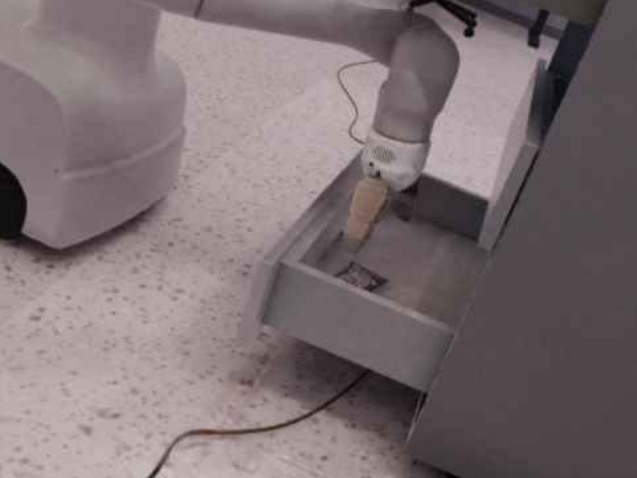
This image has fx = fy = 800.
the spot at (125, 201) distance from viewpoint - 4.4ft
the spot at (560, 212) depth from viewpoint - 2.8ft
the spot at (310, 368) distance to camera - 4.1ft
